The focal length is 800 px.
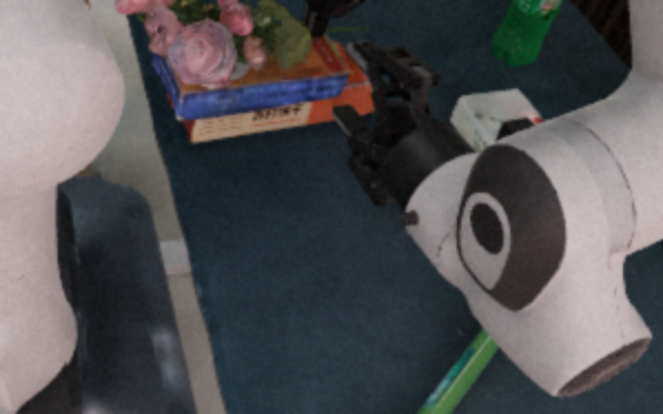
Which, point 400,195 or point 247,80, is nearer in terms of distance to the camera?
point 400,195

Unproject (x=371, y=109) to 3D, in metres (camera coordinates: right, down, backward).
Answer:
(0.049, -0.119, -0.976)

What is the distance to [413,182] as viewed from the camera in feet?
1.997

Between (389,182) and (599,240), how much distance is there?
0.204 meters

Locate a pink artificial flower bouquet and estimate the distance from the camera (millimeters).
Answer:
(194, 43), 759 millimeters

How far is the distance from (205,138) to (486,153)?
45.5 centimetres

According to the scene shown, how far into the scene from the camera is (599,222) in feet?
1.508

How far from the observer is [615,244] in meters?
0.473

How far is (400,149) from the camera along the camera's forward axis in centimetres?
62.4

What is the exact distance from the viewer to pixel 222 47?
76.1 centimetres

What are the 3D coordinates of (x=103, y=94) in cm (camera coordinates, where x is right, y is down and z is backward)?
(-10.9, -5.4, -37.6)

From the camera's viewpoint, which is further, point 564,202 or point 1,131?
point 564,202

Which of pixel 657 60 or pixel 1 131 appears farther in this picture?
pixel 657 60

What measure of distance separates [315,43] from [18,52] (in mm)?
583

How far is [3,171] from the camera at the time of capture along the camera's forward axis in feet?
1.193

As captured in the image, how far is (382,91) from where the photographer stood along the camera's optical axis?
66.1 centimetres

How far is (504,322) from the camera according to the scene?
0.533 metres
